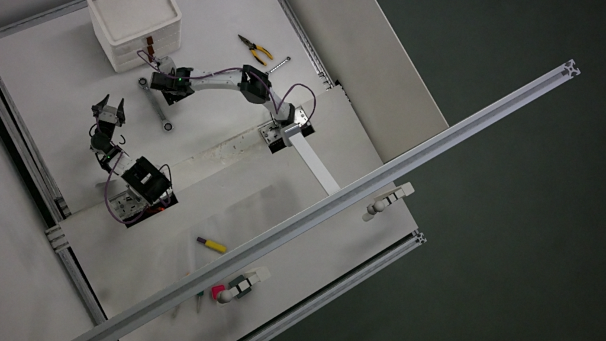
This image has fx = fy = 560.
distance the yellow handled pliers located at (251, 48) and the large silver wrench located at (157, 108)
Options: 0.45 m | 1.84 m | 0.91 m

0.45 m

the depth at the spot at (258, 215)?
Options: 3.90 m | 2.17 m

2.17 m

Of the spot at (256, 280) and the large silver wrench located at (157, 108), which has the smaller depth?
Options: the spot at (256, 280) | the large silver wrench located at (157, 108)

the spot at (256, 280)

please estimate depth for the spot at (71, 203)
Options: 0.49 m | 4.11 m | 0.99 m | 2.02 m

2.02 m

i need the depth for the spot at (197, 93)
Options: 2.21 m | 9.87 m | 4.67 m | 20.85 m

2.21 m

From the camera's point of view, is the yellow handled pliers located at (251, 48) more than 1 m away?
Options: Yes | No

Yes

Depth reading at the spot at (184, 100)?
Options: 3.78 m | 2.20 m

2.20 m

